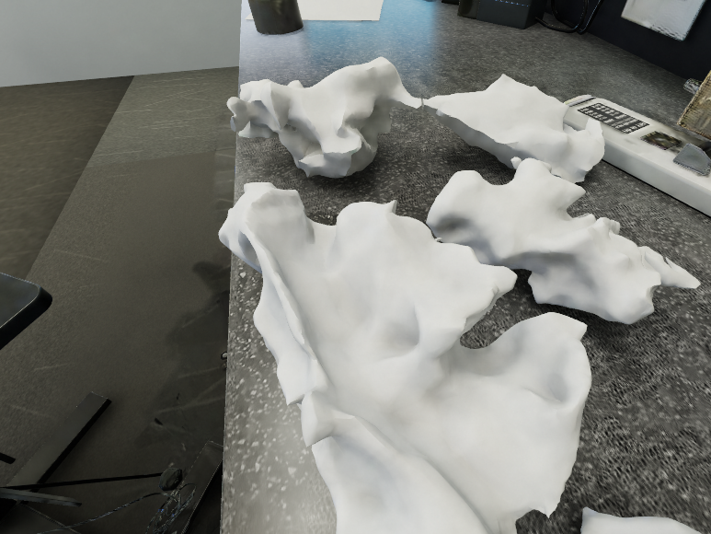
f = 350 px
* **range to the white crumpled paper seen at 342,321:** 128 mm.
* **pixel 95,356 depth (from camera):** 1283 mm.
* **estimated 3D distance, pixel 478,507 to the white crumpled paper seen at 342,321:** 71 mm.
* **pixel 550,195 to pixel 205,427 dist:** 1141 mm.
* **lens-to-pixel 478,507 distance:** 83 mm.
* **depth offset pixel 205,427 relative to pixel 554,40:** 440 mm.
